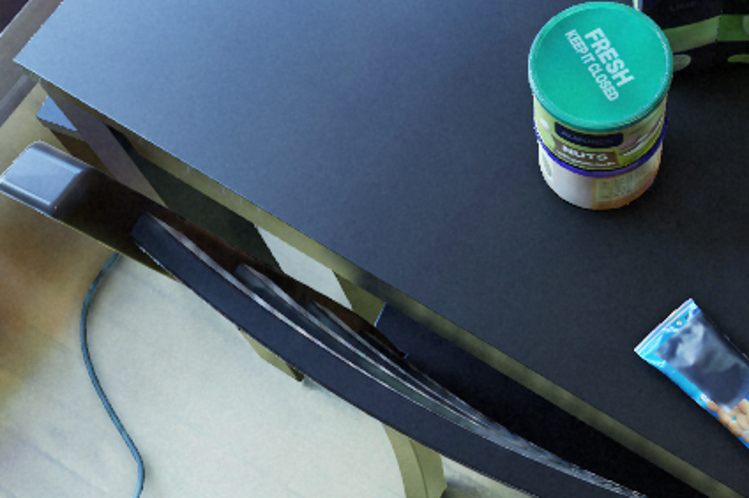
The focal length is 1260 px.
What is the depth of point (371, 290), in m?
0.960
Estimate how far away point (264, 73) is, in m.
0.923
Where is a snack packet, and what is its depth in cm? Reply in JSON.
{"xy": [735, 387], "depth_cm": 80.8}
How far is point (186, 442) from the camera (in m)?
1.609
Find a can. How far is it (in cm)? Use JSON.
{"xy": [574, 195], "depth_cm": 85.4}
